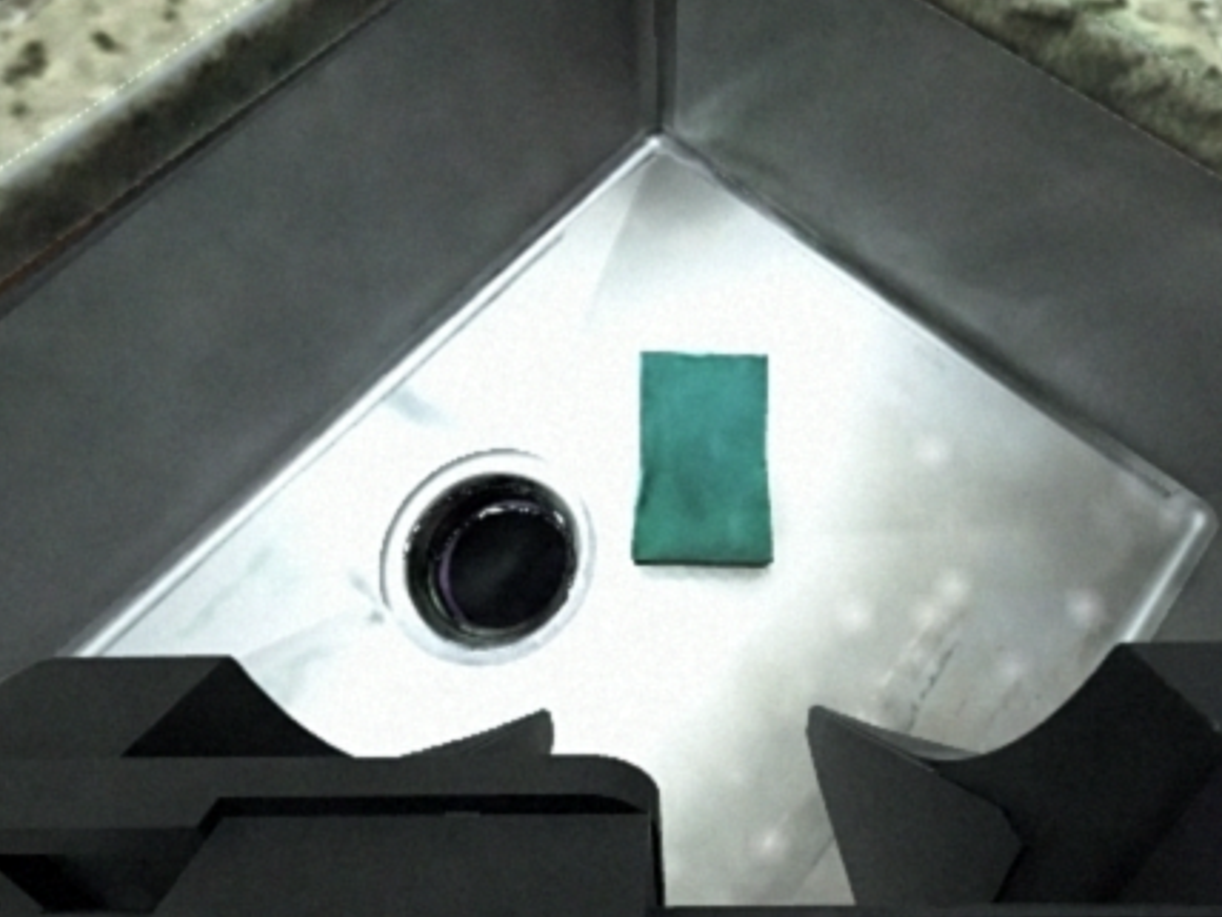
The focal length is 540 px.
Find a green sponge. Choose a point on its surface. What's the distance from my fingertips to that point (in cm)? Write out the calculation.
Where the fingertips would meet: pixel (680, 724), depth ≈ 15.5 cm
Green sponge: pixel (706, 495), depth ≈ 26.6 cm
Forward = object depth − fingertip depth = 26.6 − 15.5 = 11.1 cm
Right of the fingertips ≈ 1.4 cm
Down from the fingertips ≈ -6.6 cm
Total distance = √(forward² + right² + down²) = √(11.1² + 1.4² + (-6.6)²) = 13.0 cm
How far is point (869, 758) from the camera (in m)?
0.107
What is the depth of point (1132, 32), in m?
0.169
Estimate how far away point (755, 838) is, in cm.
24.8
